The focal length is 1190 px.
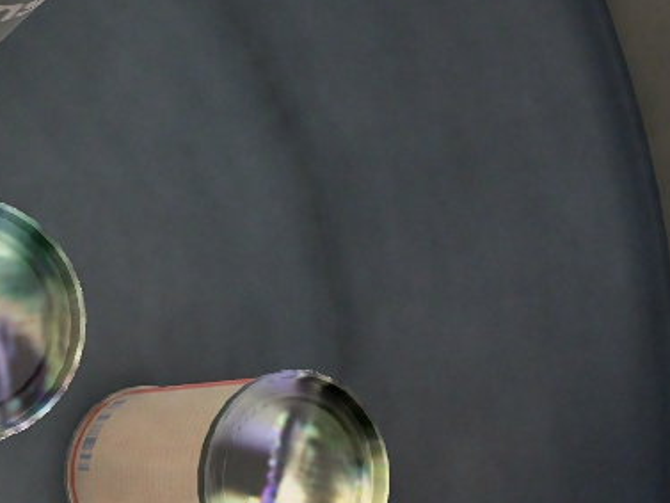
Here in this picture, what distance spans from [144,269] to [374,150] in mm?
79

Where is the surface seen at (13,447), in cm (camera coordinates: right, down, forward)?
(-9.0, 5.5, 32.6)

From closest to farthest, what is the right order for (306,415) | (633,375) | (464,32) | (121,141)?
(306,415), (633,375), (464,32), (121,141)

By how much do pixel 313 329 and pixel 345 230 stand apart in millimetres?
34

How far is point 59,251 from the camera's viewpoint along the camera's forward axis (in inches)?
9.82

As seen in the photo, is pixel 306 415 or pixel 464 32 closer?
pixel 306 415

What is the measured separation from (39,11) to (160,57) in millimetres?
40

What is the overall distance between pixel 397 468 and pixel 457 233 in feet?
0.247

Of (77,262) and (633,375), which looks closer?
(633,375)

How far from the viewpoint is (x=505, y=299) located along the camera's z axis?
342 millimetres

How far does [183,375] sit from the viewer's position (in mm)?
358

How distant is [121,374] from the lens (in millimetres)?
347

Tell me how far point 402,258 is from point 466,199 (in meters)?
0.031

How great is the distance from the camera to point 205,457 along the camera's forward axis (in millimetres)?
262

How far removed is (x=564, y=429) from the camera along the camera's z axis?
32.5 centimetres

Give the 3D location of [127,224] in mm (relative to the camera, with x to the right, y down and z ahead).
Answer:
(-62, -8, 355)

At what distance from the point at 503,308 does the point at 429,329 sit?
2.9cm

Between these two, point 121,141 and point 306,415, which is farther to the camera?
point 121,141

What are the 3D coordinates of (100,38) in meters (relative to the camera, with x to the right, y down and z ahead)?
(-0.071, -0.064, 0.358)

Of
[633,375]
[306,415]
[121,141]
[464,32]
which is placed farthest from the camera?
[121,141]

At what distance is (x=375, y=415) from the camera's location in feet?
1.234

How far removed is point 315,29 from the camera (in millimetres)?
367

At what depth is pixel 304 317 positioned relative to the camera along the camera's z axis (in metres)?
0.385
